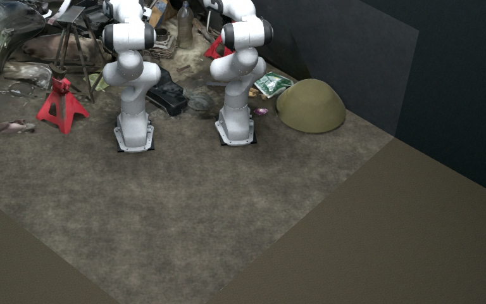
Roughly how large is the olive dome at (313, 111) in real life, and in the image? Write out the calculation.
Actual span ≈ 28.7 cm
Endpoints: (290, 86), (330, 130)
Apparent span = √((330 - 290)² + (130 - 86)²) = 59 px
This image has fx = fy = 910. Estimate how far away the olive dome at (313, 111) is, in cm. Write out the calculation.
Distance from the camera = focal length × actual span / apparent span = 910 × 28.7 / 59 = 442.7 cm
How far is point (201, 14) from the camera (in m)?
4.88
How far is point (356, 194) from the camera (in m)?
4.06
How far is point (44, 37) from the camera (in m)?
4.48
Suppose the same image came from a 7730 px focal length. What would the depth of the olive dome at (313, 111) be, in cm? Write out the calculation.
Distance from the camera = focal length × actual span / apparent span = 7730 × 28.7 / 59 = 3760.2 cm
